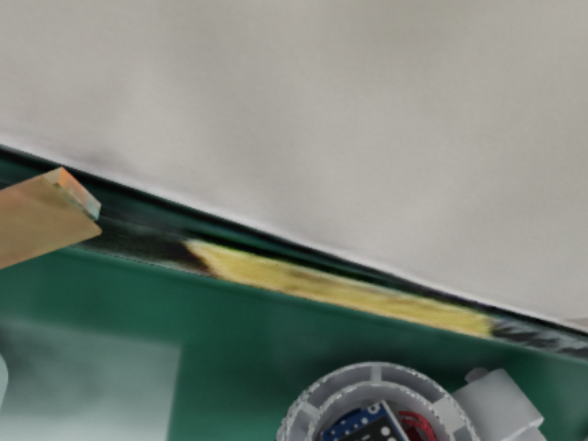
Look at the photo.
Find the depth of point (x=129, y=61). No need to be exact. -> 3 inches.
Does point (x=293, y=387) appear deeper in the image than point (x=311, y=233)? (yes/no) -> Yes.
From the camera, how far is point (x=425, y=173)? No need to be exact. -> 4 inches.
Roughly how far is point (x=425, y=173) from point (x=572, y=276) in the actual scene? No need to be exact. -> 2 inches.
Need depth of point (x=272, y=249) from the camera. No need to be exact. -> 4 inches.
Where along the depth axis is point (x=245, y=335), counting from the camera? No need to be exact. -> 6 inches.
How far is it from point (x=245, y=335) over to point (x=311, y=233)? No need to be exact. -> 2 inches.
